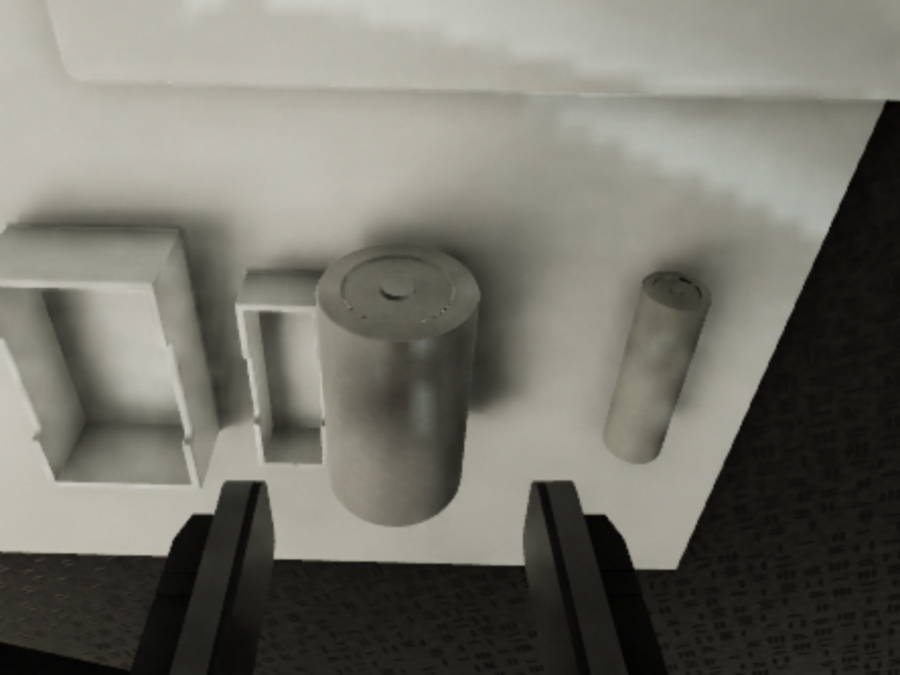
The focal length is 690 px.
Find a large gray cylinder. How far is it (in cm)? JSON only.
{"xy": [422, 317], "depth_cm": 13.3}
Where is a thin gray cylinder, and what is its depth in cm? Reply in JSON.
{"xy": [629, 430], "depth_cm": 16.9}
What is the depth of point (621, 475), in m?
0.199
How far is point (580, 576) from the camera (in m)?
0.104
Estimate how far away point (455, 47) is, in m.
0.115
